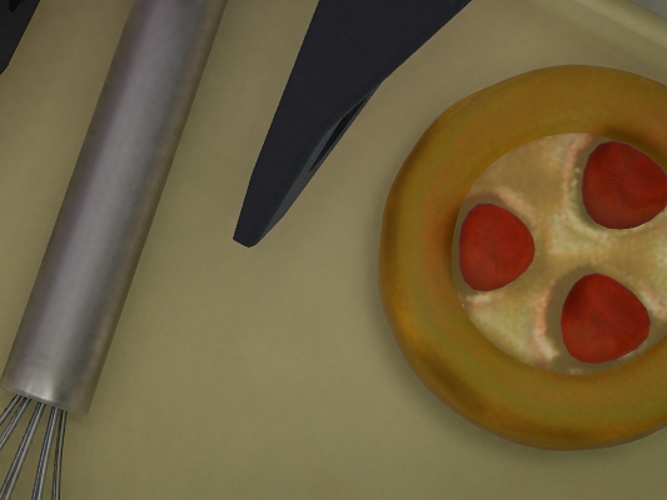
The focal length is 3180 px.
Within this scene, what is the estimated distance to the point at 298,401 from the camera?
61.7 cm

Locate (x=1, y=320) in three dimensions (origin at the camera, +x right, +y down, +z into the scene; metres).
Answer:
(-0.065, 0.014, 0.624)

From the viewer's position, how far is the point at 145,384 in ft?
2.034

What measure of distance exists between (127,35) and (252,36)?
1.07 inches

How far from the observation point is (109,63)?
2.075 feet

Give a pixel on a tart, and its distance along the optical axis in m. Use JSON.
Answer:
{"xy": [620, 249], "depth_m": 0.593}

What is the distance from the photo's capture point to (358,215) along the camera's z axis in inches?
24.53

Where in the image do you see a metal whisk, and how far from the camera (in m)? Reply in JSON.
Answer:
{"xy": [85, 238], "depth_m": 0.607}

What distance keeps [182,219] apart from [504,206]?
6.8 centimetres

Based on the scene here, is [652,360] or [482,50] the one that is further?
[482,50]

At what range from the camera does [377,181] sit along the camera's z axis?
62.4 centimetres

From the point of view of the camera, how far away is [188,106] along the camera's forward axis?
2.030 feet

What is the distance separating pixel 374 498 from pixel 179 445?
0.129 ft

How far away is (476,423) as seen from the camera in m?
0.591

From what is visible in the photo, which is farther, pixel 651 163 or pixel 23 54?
pixel 23 54

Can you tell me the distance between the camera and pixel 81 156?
24.16 inches

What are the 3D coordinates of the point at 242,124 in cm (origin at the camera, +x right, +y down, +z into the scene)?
(-1.8, -2.5, 62.8)
